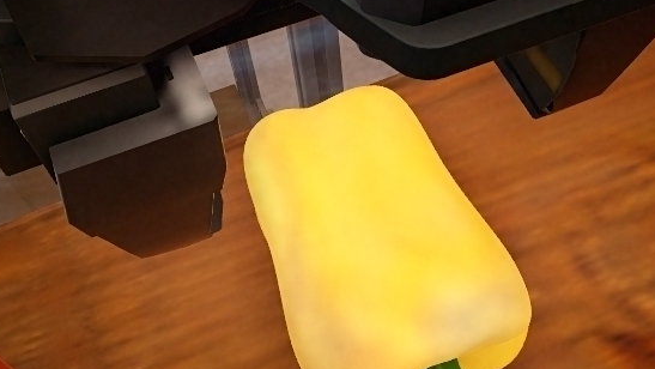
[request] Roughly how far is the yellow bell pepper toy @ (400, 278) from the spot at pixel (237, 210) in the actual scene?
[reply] around 63 millimeters
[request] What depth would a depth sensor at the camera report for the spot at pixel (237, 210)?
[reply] around 193 millimeters
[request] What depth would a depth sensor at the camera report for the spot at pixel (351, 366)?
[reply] around 134 millimeters
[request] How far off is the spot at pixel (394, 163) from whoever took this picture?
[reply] around 152 millimeters
